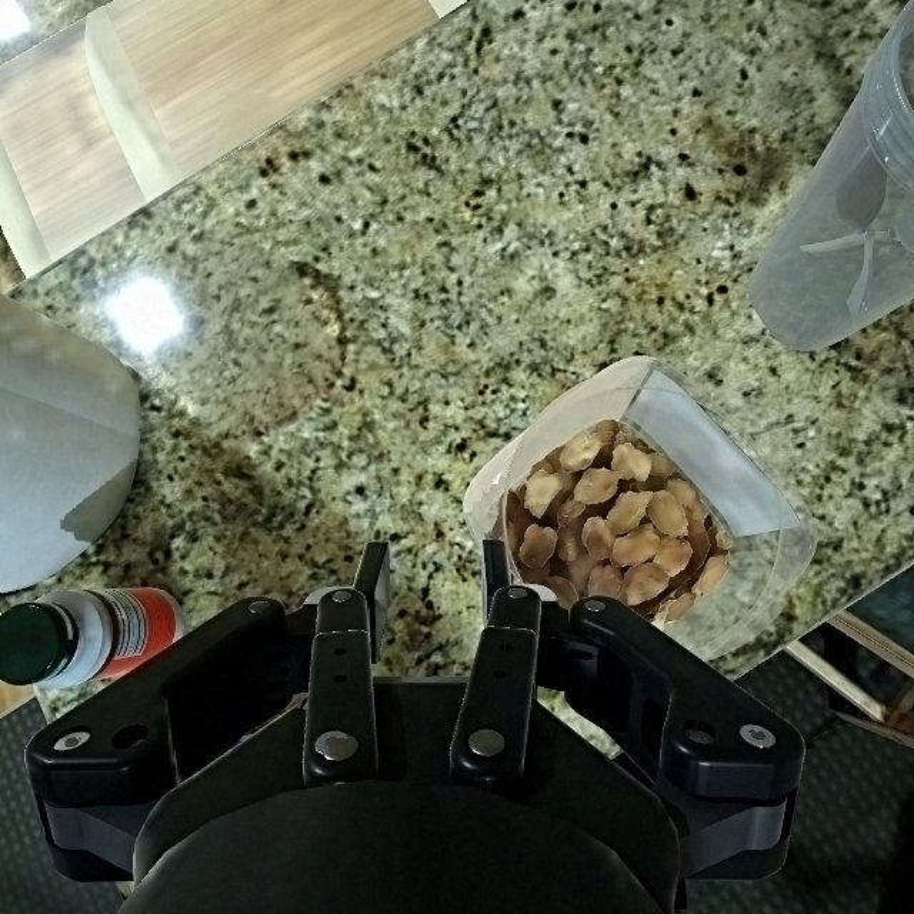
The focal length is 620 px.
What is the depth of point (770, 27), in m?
0.439
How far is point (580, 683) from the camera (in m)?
0.149
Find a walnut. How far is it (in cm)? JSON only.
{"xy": [603, 486], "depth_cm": 33.3}
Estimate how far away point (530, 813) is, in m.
0.068
